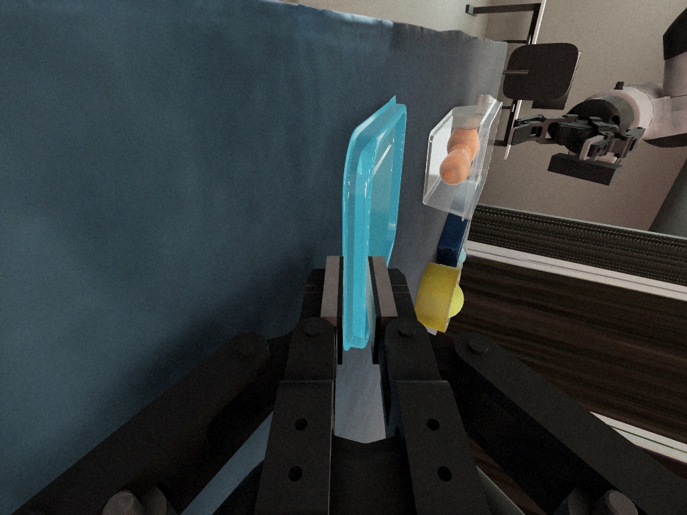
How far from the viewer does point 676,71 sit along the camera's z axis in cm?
45.0

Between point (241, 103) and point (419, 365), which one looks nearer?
point (419, 365)

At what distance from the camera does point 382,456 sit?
0.219 feet

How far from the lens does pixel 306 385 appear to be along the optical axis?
0.07 metres

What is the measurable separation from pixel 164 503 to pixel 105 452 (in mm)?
16

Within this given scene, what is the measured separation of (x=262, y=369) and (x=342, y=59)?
14.2 centimetres

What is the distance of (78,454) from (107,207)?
0.210 ft

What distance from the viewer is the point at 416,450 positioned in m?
0.06

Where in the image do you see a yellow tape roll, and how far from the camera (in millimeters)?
(436, 303), 490 millimeters

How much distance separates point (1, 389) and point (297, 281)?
11.0 cm

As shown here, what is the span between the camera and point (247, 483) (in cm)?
6.4

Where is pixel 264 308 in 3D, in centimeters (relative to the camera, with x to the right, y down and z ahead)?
(-3.5, 2.3, 14.5)

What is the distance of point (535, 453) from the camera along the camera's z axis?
7.5 centimetres

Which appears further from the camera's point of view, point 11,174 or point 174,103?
point 174,103

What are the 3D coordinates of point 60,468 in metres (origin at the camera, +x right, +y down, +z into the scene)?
(-0.070, 0.052, 0.082)

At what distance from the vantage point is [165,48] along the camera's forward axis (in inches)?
3.20

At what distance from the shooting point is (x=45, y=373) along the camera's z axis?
7.4 cm

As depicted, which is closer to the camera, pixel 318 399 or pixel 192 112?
pixel 318 399

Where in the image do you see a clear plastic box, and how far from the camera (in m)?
(473, 145), 0.315 m
